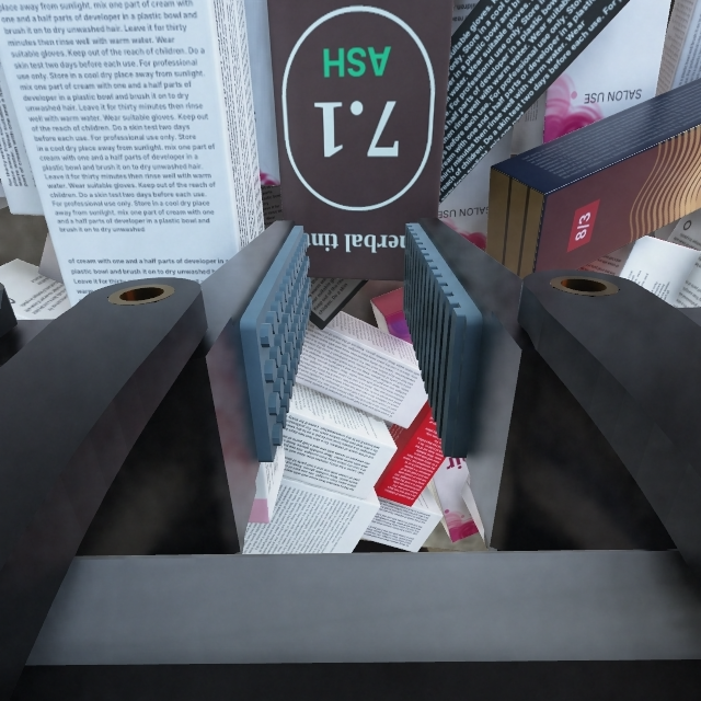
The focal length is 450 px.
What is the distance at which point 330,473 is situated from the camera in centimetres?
19.1

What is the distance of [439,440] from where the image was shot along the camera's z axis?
0.226 m

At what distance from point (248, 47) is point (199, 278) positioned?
0.197 feet

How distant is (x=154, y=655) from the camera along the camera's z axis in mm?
20

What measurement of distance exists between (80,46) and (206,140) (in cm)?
2.9

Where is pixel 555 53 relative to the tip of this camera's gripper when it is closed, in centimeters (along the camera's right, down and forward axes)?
(5.5, -6.3, 1.6)

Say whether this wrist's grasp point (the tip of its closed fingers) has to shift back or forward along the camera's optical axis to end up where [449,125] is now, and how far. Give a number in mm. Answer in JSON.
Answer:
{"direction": "forward", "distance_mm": 27}

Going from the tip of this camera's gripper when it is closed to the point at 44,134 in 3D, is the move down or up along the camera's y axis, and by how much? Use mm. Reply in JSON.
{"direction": "up", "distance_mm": 28}

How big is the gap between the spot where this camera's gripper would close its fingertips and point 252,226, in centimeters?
3.2

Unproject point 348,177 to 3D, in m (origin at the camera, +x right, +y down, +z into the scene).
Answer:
(0.000, -0.047, 0.122)

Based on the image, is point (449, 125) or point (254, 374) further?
point (449, 125)

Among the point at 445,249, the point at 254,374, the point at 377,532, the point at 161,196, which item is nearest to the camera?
the point at 254,374

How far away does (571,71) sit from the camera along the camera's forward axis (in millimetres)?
162

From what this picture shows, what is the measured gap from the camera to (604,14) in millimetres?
120

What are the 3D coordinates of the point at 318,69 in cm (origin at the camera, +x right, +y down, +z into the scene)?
(-0.8, -7.0, 11.2)

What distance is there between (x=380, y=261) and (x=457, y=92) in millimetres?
55

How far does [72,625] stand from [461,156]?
5.83 inches

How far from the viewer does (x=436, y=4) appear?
103mm

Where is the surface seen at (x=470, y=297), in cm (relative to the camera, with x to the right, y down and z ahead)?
(1.6, -0.7, 6.0)

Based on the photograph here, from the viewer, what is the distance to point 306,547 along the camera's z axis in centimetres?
20.4

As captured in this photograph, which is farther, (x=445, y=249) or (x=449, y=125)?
(x=449, y=125)

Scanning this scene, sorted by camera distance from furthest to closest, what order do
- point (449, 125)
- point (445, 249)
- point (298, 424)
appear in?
point (298, 424), point (449, 125), point (445, 249)

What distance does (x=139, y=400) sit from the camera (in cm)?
3.0

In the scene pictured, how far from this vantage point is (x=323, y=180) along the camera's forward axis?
124 mm

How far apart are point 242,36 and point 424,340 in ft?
0.289

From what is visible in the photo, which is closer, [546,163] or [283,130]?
[283,130]

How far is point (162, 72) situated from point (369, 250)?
0.064 metres
